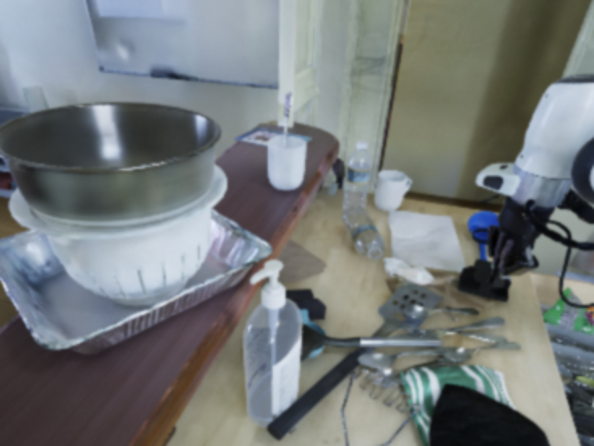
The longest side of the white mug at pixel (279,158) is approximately 12.3 centimeters.
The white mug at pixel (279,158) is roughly 7.8 centimeters across.
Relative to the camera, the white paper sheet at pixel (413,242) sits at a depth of 103.6 centimeters.
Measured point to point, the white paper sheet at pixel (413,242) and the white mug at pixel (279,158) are 42.0 centimeters apart.
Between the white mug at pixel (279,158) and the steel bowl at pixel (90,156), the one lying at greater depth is the white mug.
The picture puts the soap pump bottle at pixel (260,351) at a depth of 50.1 centimeters.
